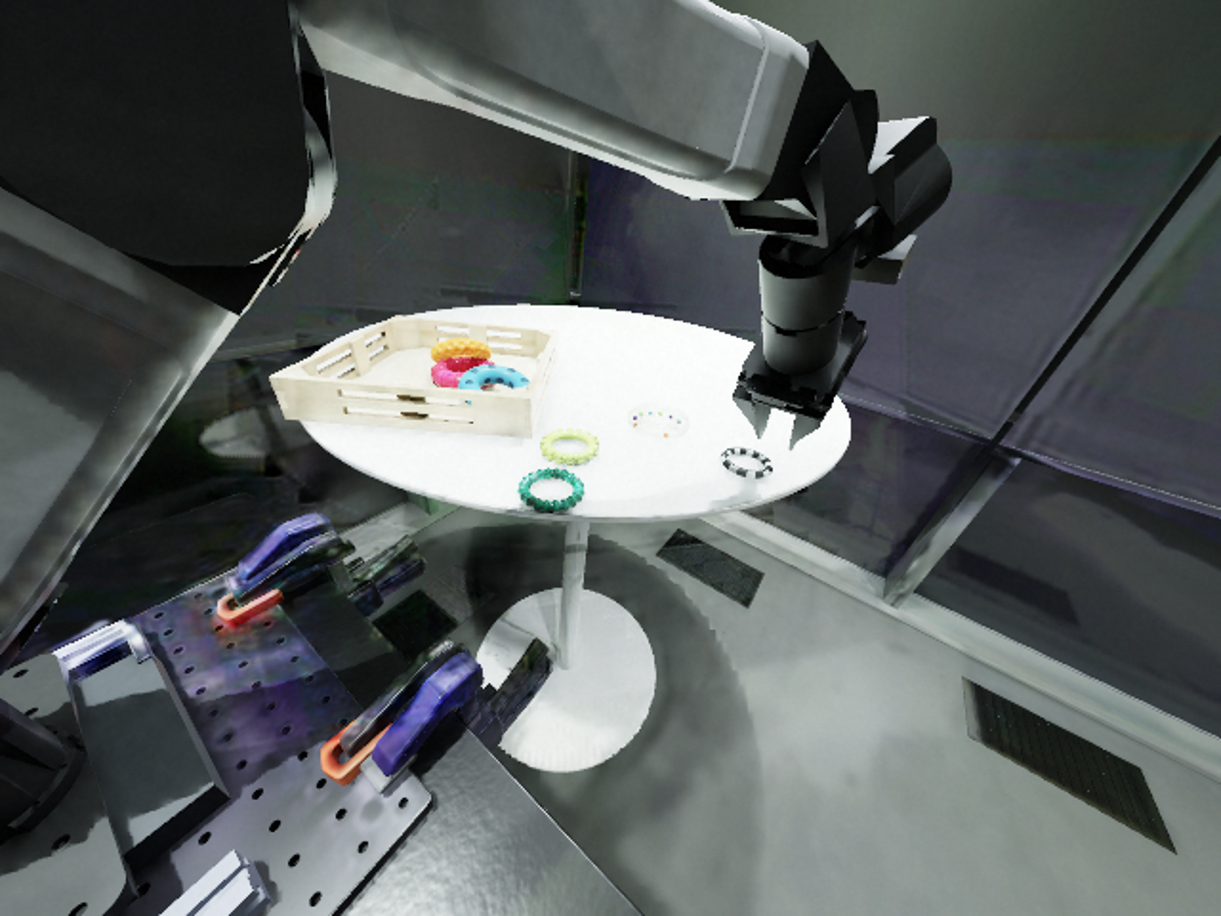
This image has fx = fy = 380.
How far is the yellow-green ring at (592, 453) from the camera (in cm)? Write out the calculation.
Real span ~ 6.5 cm
Opposite edges: (540, 446), (598, 446)
Span in the image = 598 - 540 = 58 px
Depth = focal length * real span / span in the image = 380 * 6.5 / 58 = 42.6 cm
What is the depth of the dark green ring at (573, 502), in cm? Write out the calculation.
Real span ~ 6.2 cm
Opposite edges: (517, 490), (583, 490)
Span in the image = 583 - 517 = 66 px
Depth = focal length * real span / span in the image = 380 * 6.2 / 66 = 35.7 cm
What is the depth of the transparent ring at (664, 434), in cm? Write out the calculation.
Real span ~ 8.0 cm
Opposite edges: (628, 421), (690, 421)
Span in the image = 690 - 628 = 62 px
Depth = focal length * real span / span in the image = 380 * 8.0 / 62 = 49.0 cm
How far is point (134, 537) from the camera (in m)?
0.412
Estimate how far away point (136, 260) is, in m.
0.109
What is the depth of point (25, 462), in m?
0.127
